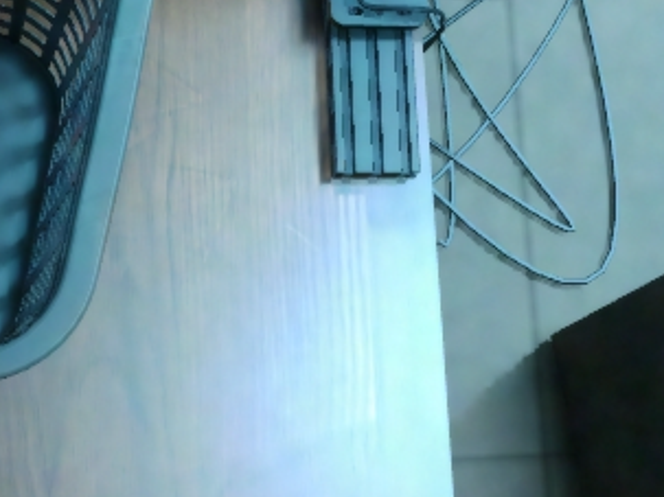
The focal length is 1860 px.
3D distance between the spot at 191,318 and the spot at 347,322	0.1 m
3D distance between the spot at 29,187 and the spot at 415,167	0.3 m
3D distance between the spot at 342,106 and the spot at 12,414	0.3 m
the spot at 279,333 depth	1.3 m
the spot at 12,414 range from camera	1.3 m
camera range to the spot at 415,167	1.3 m
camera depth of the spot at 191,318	1.3 m
